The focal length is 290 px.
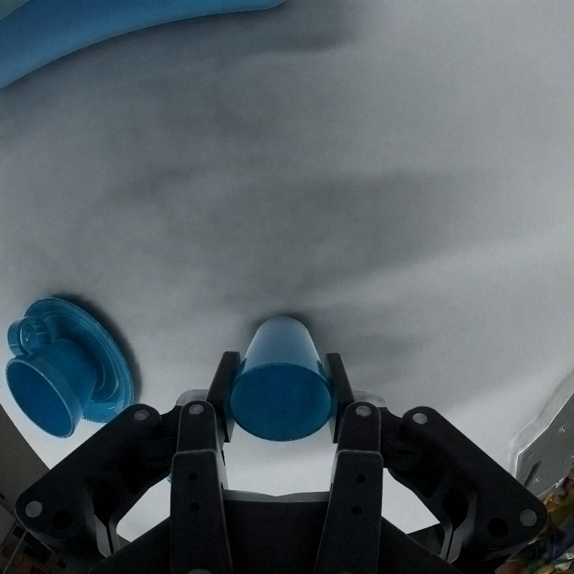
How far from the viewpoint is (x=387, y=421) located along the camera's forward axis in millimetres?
86

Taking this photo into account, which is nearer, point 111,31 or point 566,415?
point 111,31

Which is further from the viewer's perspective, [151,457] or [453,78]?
[453,78]

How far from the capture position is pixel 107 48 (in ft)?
0.338

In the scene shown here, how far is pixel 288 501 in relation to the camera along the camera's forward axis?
5.7 centimetres

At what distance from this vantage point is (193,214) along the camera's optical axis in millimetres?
135

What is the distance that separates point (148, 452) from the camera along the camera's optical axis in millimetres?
77

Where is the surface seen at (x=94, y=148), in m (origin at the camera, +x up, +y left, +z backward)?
(0.075, 0.105, -0.122)

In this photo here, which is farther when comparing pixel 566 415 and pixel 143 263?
pixel 566 415

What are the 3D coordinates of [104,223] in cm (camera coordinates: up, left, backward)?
(3.5, 10.0, -13.5)

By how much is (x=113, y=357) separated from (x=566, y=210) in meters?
0.319

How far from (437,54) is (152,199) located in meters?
0.172

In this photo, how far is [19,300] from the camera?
14.9 cm

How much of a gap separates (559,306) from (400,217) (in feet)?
0.521

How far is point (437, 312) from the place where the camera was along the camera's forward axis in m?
0.153

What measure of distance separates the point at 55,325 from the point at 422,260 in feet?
0.752

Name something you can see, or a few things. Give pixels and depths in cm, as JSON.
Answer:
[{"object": "small blue cup", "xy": [277, 380], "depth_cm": 14.6}]

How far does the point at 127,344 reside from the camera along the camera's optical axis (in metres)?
0.158
